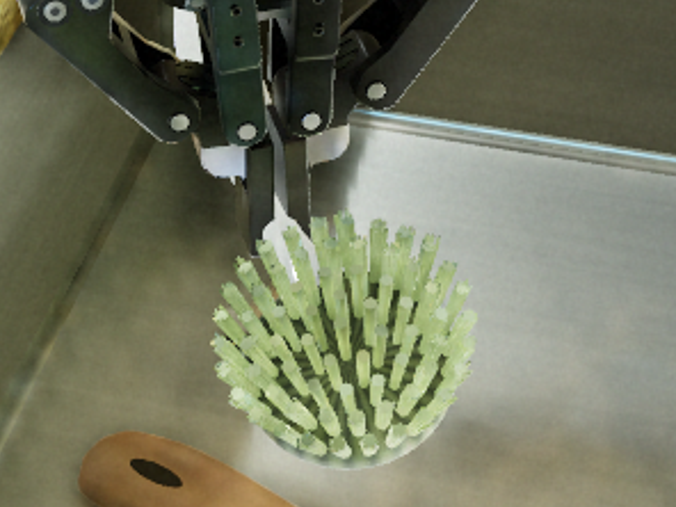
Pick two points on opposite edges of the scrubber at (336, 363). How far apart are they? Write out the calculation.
Real size: about 6.5 cm
Endpoints: (308, 462), (377, 219)
Size in the image = sqrt((377 - 308)^2 + (462 - 219)^2) = 253 px
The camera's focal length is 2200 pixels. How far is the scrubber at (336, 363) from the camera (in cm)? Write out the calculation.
Depth = focal length * real size / size in the image = 2200 * 6.5 / 253 = 56.5 cm
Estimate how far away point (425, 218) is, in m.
0.868
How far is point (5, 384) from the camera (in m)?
0.790
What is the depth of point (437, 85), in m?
0.891
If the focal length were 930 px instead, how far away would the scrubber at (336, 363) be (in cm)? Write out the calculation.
Depth = focal length * real size / size in the image = 930 * 6.5 / 253 = 23.9 cm
